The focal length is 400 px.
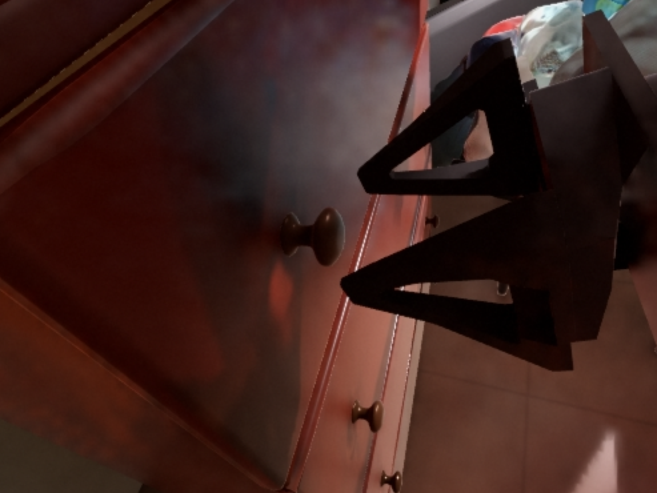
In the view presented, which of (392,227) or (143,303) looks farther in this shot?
(392,227)

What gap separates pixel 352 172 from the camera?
296 mm

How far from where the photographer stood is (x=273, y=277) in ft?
0.59

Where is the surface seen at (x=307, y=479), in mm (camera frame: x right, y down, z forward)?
(-14, 147, 248)

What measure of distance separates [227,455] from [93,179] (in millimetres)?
125

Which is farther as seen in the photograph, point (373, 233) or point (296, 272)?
point (373, 233)

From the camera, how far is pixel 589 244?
9.6 cm

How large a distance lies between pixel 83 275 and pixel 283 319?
11.5 centimetres

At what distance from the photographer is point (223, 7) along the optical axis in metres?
0.13

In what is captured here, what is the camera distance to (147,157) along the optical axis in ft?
0.34

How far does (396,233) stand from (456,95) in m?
0.35

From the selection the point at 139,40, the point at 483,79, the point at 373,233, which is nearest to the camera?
the point at 139,40

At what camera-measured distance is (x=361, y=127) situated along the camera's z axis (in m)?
0.31

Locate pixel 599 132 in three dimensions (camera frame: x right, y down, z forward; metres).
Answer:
(0.074, -0.031, 0.118)

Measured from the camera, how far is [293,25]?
184 mm

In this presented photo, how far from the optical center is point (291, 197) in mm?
193

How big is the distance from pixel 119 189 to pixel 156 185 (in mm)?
13

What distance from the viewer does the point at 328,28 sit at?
0.23 m

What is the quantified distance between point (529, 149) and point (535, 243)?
0.307ft

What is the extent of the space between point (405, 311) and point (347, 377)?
0.19 metres

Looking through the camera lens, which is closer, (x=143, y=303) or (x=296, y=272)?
(x=143, y=303)

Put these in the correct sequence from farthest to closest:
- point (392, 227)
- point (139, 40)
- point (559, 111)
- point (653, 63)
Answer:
point (653, 63) > point (392, 227) > point (559, 111) > point (139, 40)

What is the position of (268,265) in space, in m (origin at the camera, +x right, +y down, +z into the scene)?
(-0.027, 0.009, 0.175)
